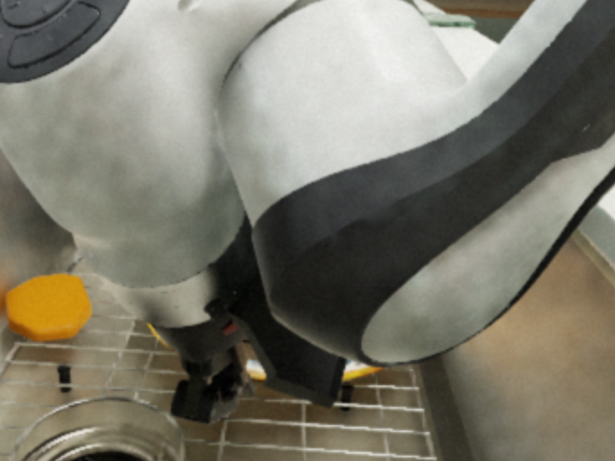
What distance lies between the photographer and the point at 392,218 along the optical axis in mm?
189

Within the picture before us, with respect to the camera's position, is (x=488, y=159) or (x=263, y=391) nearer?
(x=488, y=159)

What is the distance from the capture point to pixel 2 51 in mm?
206

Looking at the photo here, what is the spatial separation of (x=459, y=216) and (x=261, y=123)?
79 millimetres

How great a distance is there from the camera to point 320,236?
19.6cm

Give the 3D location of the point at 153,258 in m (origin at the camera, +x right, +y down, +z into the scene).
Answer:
(-0.068, 0.012, 0.285)

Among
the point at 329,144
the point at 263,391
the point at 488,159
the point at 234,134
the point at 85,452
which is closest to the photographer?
the point at 488,159

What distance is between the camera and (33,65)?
0.659 feet

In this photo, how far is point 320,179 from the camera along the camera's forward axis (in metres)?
0.203

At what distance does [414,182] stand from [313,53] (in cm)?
6.7

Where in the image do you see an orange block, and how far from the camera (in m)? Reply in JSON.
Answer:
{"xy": [49, 314], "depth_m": 0.577}

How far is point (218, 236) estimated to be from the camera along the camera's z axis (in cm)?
29.8

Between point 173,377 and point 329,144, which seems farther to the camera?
point 173,377

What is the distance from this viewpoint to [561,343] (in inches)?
14.31

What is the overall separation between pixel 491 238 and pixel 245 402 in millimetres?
402

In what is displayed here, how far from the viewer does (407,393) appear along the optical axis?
0.575 meters

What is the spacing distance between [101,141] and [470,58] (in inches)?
22.82

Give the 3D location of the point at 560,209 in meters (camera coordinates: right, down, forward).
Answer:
(0.075, -0.006, 0.204)
